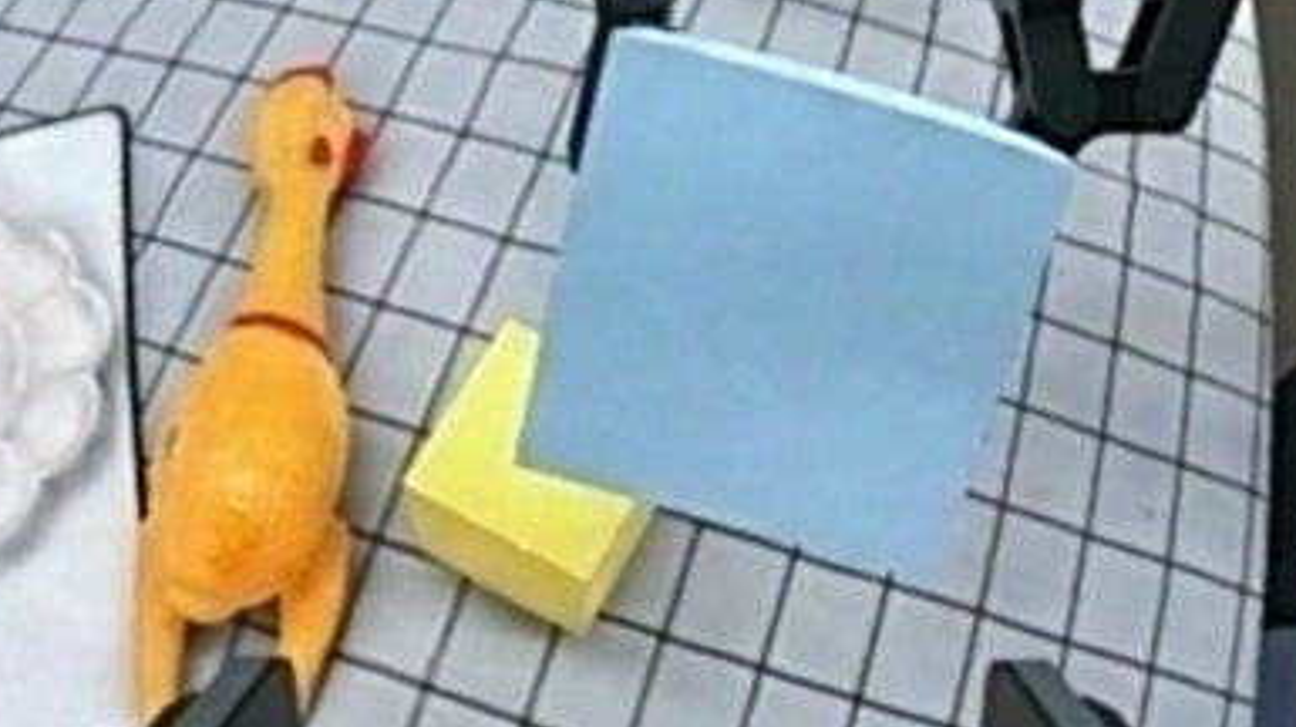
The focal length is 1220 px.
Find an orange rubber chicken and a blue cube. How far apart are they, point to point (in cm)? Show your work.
Orange rubber chicken: pixel (287, 449), depth: about 41.3 cm
Blue cube: pixel (799, 284), depth: about 17.8 cm
Gap across the image: about 14.8 cm
Depth gap = 41.3 - 17.8 = 23.5 cm
Distance = sqrt(gap across the image^2 + depth gap^2) = sqrt(14.8^2 + 23.5^2) = 27.8 cm
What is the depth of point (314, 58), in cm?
54.6
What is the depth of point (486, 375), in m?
0.414
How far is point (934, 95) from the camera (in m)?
0.567
